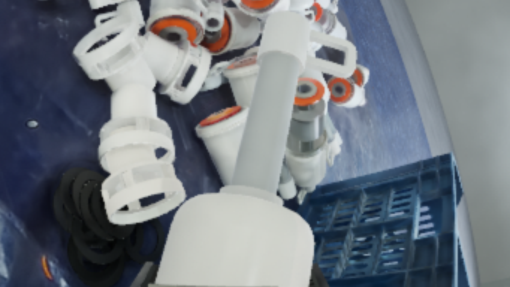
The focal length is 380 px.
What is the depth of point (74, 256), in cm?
33.4
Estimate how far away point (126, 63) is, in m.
0.391
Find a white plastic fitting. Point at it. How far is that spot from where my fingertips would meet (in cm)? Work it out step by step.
Where the fingertips would meet: at (231, 276), depth ≈ 18.3 cm
White plastic fitting: at (144, 117), depth ≈ 38.1 cm
Ahead = object depth − fingertip depth = 38.1 − 18.3 = 19.8 cm
Right of the fingertips ≈ -9.5 cm
Down from the fingertips ≈ -7.8 cm
Total distance = √(ahead² + right² + down²) = √(19.8² + (-9.5)² + (-7.8)²) = 23.3 cm
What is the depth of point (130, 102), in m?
0.401
